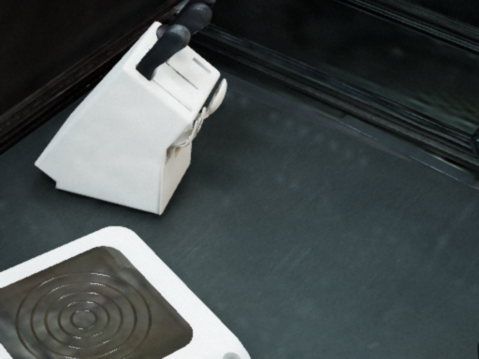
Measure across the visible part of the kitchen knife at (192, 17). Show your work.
True size ~ 1.7 cm
Opposite edges: (185, 10), (202, 27)
Apparent size = sqrt((202 - 185)**2 + (27 - 10)**2) = 24 px
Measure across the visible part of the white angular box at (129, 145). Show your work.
True size ~ 14.2 cm
Opposite edges: (91, 197), (198, 54)
Apparent size = sqrt((198 - 91)**2 + (197 - 54)**2) = 179 px
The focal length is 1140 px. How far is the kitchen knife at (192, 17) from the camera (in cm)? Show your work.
Distance from the camera = focal length * true size / apparent size = 1140 * 1.7 / 24 = 80.8 cm
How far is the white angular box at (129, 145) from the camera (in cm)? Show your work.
Distance from the camera = focal length * true size / apparent size = 1140 * 14.2 / 179 = 90.4 cm
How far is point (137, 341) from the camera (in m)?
0.75
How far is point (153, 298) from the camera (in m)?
0.79
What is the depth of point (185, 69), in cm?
85.7
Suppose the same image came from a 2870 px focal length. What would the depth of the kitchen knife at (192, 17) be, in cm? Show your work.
Distance from the camera = focal length * true size / apparent size = 2870 * 1.7 / 24 = 203.3 cm
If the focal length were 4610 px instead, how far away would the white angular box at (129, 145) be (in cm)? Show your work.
Distance from the camera = focal length * true size / apparent size = 4610 * 14.2 / 179 = 365.7 cm
